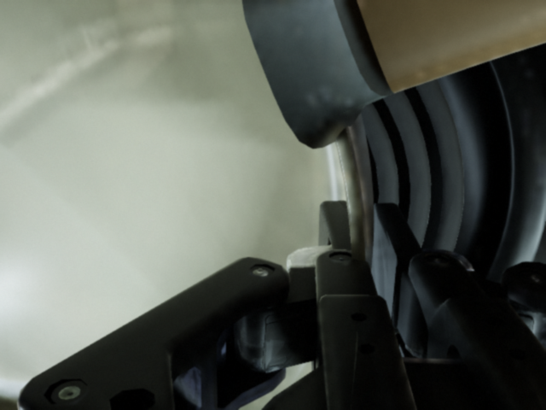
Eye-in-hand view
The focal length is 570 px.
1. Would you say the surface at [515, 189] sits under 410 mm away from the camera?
Yep
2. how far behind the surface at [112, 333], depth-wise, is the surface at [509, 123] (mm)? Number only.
100
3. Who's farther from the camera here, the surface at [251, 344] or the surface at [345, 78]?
surface at [251, 344]
